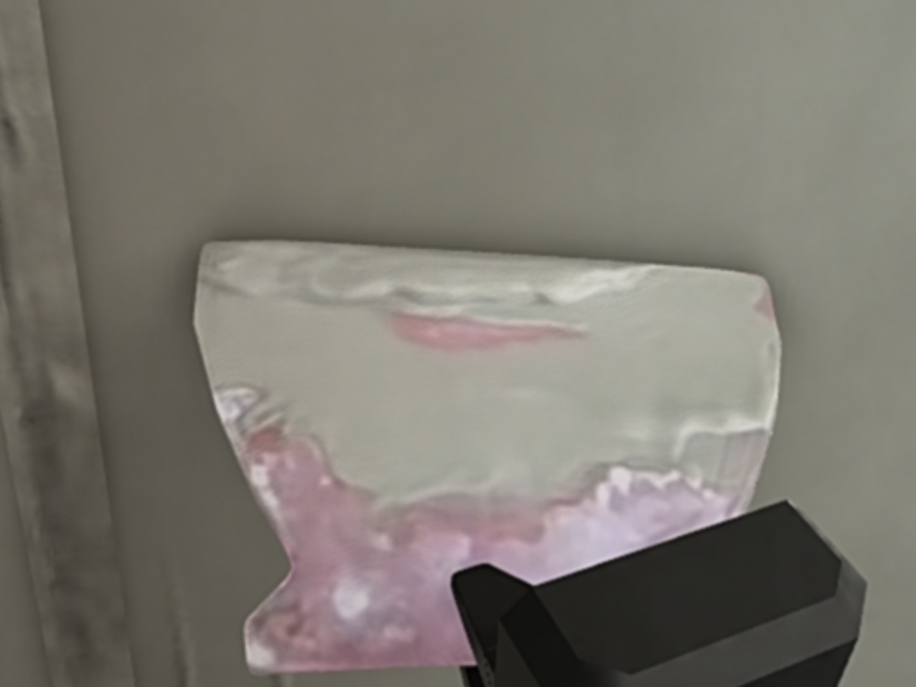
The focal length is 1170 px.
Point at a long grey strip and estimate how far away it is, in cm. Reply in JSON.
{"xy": [20, 186], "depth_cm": 32.5}
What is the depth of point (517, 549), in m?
0.309
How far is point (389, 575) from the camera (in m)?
0.301
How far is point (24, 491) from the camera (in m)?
0.363
